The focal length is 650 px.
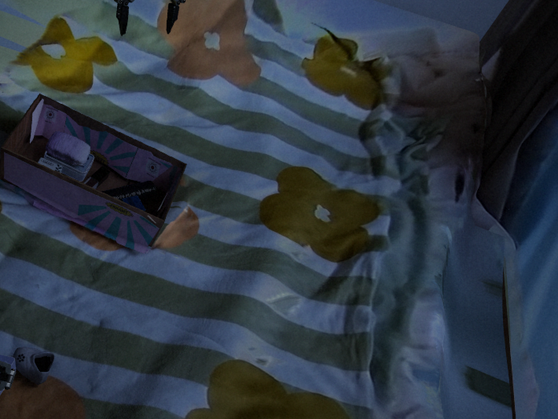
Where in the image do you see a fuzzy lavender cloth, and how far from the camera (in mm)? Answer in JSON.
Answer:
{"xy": [56, 143], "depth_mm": 1235}

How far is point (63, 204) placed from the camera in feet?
3.954

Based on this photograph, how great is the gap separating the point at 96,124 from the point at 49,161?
11.8 cm

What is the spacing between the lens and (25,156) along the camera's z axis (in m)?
1.254

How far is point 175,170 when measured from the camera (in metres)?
1.316

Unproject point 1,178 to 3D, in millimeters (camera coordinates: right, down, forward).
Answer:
(-527, -60, 1194)

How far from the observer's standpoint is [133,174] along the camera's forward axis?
132.5 centimetres

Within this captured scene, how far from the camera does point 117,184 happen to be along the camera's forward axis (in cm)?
131.6

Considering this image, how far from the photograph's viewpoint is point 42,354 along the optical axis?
990 millimetres

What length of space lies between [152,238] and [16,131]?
0.322 m

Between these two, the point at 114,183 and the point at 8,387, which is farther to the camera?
the point at 114,183

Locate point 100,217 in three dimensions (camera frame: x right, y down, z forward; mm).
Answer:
(-338, 15, 1204)

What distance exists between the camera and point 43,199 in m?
1.203

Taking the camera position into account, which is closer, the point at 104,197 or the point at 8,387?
the point at 8,387

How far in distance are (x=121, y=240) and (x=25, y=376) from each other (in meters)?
0.338

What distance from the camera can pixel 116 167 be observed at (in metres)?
1.327

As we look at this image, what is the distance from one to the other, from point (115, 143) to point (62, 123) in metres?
0.114
